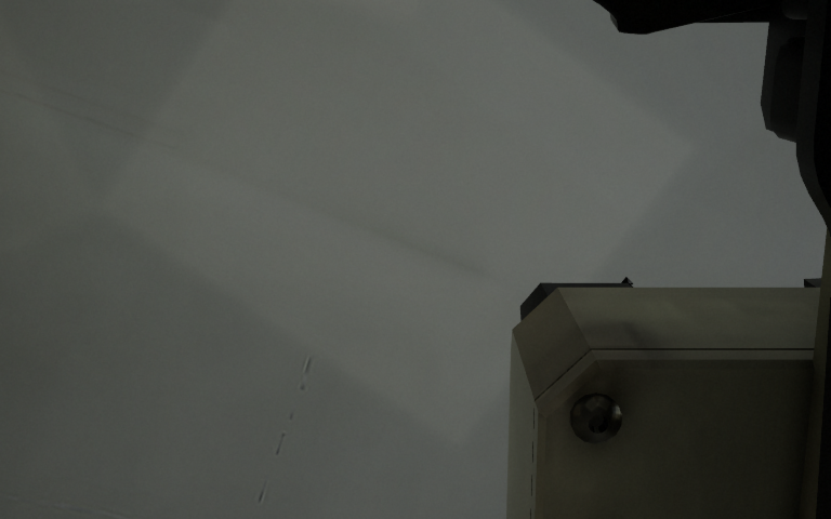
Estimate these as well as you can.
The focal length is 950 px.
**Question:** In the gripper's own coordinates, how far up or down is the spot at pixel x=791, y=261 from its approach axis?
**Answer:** down: 0.5 inches

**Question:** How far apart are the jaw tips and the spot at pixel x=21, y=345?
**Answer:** 3.5 inches

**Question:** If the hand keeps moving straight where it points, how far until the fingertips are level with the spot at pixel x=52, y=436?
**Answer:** 1.3 inches

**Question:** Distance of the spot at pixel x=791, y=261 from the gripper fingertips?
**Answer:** 5.3 inches

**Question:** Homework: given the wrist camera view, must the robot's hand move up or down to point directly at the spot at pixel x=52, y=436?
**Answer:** down

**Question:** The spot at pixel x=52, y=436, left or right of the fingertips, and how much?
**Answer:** left: 2.8 inches

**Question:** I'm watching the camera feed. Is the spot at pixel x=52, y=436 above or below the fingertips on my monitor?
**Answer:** below

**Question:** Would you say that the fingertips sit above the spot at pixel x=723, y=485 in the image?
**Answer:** yes

